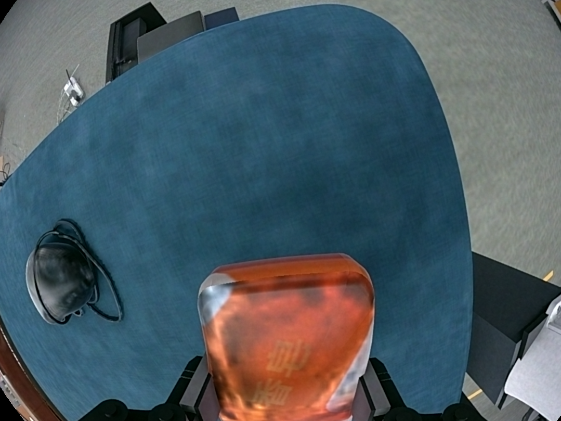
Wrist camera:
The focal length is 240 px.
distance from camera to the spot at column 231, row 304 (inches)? 2.6 in
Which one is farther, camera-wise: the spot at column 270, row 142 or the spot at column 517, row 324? the spot at column 517, row 324
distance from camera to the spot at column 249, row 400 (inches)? 2.7 in
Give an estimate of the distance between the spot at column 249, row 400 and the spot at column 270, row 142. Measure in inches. 5.0 in
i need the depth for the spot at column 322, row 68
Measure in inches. 4.9 in
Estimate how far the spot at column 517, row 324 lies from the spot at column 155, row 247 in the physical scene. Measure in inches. 15.7 in
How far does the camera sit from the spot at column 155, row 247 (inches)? 5.6 in
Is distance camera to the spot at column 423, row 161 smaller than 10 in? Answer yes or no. yes
